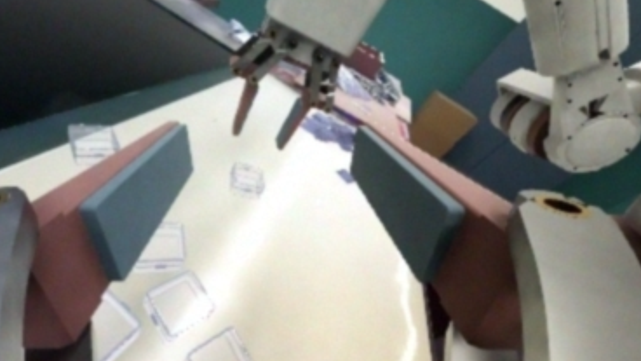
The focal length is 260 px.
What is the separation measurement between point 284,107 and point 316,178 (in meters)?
0.22

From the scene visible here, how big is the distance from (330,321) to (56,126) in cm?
33.7

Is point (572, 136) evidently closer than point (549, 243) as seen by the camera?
No

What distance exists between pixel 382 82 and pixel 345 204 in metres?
0.84

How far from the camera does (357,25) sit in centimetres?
23.6

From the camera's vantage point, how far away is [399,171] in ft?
0.23

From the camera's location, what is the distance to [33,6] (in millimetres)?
350

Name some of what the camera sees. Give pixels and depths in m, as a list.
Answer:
- clear plastic box (249,175): 0.305 m

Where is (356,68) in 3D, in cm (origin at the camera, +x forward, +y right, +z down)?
(109.4, 10.5, -42.7)

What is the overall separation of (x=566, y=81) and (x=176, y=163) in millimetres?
344

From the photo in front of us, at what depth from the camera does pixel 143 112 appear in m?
0.31

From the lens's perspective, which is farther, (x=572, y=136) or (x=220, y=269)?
(x=572, y=136)

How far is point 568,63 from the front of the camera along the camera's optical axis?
27.5 centimetres

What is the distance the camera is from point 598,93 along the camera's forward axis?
0.30 m

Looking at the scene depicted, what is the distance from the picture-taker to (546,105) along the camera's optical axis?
350 millimetres

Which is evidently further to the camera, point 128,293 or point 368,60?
point 368,60

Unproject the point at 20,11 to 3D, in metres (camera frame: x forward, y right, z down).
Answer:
(0.324, -0.455, -0.255)

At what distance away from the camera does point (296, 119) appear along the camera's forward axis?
0.29 meters
